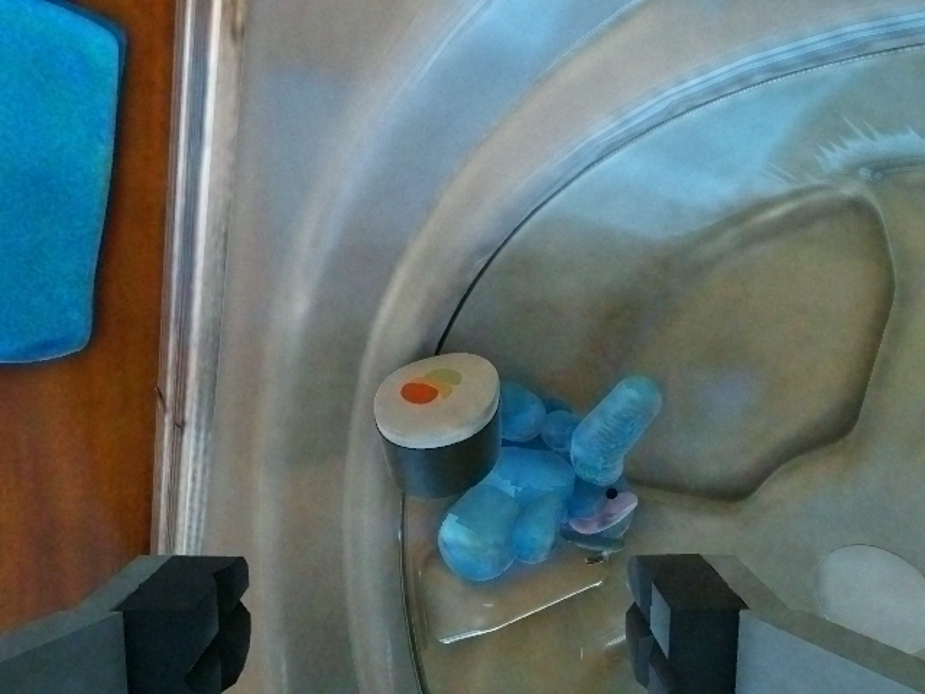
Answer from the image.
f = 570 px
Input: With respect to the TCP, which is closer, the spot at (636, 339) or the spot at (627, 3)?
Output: Go with the spot at (627, 3).
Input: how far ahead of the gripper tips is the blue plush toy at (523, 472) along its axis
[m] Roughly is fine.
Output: It's 0.09 meters.
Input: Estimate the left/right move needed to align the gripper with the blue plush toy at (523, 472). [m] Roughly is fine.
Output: About 0.02 meters right.
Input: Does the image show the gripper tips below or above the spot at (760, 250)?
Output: The gripper tips appear below the spot at (760, 250) in the image.
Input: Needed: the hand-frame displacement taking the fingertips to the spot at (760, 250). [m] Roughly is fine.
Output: It's 0.10 meters right, 0.06 meters up and 0.10 meters forward.
